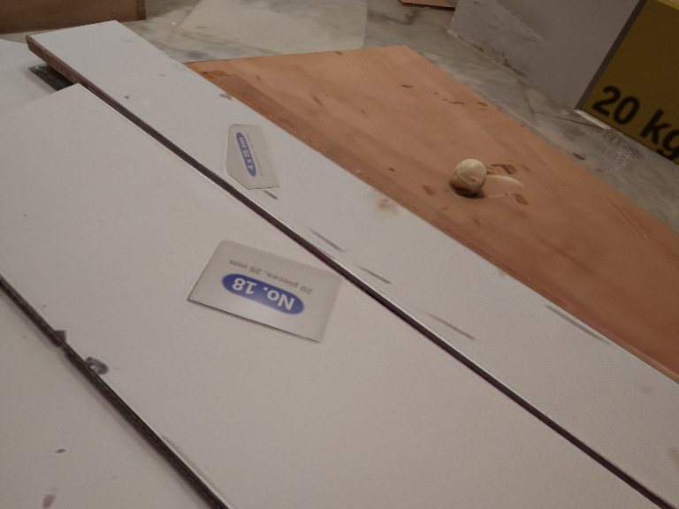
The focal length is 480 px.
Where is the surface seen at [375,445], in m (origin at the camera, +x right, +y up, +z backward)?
(0.026, -0.138, -0.349)

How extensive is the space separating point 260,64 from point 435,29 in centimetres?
96.9

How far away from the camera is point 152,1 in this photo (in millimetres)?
1232

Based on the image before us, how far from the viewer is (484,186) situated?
663 millimetres

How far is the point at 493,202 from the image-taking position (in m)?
0.64

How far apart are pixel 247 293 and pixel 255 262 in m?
0.04

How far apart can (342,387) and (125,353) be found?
16.7 centimetres

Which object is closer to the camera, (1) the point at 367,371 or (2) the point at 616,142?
(1) the point at 367,371

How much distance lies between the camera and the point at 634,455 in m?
0.37

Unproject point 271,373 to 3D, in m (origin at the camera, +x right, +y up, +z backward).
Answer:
(-0.052, -0.092, -0.374)

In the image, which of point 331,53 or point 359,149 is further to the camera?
point 331,53

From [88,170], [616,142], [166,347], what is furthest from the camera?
[616,142]

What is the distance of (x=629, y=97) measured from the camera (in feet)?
4.02

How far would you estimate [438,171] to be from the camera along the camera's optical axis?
663mm

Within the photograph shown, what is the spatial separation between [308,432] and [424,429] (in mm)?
87

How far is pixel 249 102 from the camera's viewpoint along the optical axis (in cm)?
67.5

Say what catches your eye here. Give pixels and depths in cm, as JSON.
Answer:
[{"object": "white packet", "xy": [301, 313], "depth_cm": 40.8}, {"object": "small packet", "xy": [241, 153], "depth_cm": 52.9}]

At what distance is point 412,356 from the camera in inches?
15.68
